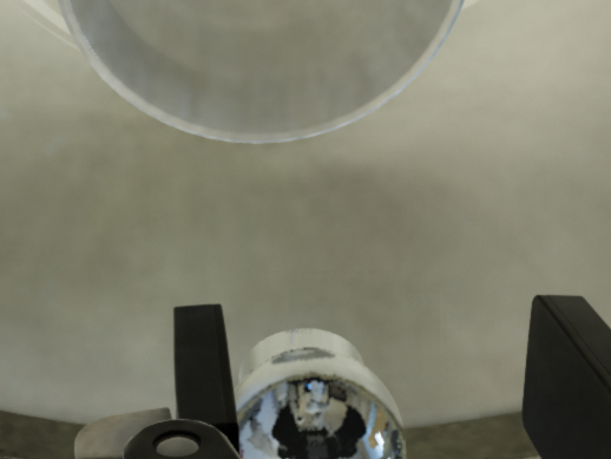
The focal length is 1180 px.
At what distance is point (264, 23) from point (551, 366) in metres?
0.179

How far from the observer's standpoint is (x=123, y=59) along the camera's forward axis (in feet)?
0.903

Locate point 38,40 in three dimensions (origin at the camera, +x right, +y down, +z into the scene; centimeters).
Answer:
(-8.7, -6.1, 37.8)

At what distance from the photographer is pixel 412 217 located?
360 millimetres

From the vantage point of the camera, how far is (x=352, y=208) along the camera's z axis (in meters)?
0.367

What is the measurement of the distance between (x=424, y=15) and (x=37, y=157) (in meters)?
0.141

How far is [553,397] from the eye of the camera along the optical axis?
0.542 ft

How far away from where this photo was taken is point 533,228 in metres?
0.343

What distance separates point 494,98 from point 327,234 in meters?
0.072

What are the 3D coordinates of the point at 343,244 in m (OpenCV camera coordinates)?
(0.011, 0.005, 0.355)

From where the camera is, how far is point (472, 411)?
0.994 ft

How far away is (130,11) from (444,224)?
0.386 ft

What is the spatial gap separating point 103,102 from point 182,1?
7.7 cm

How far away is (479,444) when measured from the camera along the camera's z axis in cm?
29.2

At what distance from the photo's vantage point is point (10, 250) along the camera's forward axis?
327 mm

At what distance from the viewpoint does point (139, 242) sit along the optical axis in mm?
348

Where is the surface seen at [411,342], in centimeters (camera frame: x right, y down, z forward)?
(2.8, 3.0, 32.1)
